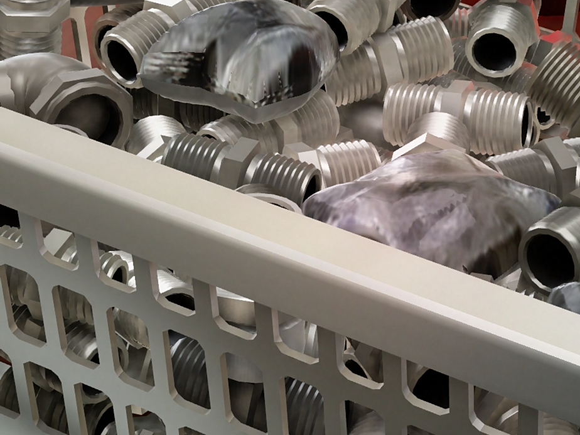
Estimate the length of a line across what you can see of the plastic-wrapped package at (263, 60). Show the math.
True size ~ 4.9 cm
Endpoints: (165, 32), (327, 78)
Size in pixels = sqrt((327 - 165)**2 + (78 - 32)**2) = 168 px
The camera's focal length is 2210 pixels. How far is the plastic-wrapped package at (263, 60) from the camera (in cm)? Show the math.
Depth = focal length * true size / size in pixels = 2210 * 4.9 / 168 = 64.5 cm
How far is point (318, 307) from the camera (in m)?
0.443
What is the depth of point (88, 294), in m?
0.509
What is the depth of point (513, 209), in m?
0.559
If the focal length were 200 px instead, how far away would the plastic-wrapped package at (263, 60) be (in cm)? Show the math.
Depth = focal length * true size / size in pixels = 200 * 4.9 / 168 = 5.8 cm
